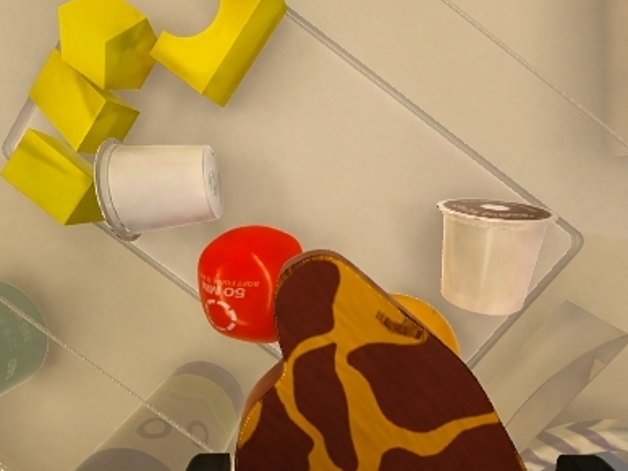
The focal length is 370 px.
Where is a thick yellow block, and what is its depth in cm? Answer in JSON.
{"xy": [67, 203], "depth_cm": 17.9}
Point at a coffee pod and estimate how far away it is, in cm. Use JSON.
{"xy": [135, 180], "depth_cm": 16.4}
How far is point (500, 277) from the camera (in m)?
0.156
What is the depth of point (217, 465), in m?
0.061
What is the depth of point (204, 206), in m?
0.172
